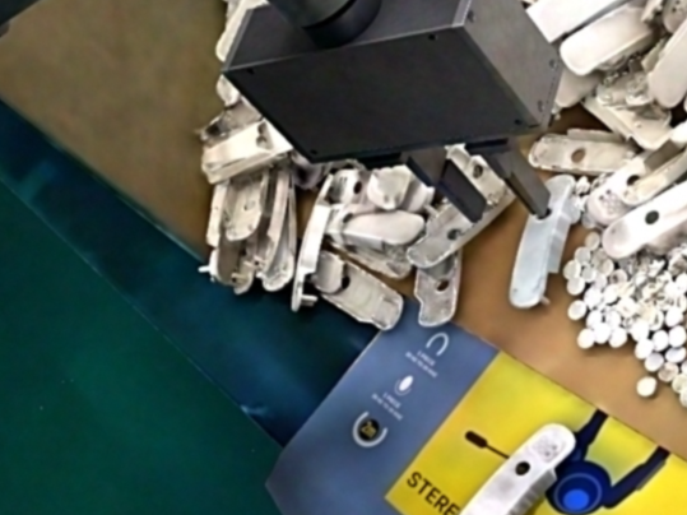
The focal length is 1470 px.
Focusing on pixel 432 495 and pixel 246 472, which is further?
pixel 246 472

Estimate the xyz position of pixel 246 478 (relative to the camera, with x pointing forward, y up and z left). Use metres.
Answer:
(1.991, -0.295, 0.129)

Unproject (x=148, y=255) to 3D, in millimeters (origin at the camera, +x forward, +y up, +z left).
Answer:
(1085, 2, 142)

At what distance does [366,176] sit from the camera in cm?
95.2

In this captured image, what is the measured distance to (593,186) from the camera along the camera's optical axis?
850 mm

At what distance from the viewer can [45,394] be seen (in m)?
2.34

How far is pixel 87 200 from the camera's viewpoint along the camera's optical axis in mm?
1167

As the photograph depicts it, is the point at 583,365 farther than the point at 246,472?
No

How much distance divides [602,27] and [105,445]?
1499 mm

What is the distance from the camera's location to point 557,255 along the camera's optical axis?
83.4 centimetres

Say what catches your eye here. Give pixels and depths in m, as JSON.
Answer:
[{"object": "white elongated plastic casing", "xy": [529, 292], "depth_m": 0.825}]

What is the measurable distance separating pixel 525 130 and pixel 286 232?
295mm

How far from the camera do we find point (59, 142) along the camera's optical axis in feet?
3.03

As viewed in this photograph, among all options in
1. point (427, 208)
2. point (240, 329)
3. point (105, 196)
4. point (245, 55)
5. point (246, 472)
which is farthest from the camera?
point (246, 472)

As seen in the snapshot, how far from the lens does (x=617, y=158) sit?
2.804ft

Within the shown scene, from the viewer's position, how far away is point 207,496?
6.618ft

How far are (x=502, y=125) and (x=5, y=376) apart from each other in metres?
1.83

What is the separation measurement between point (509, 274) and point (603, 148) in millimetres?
94
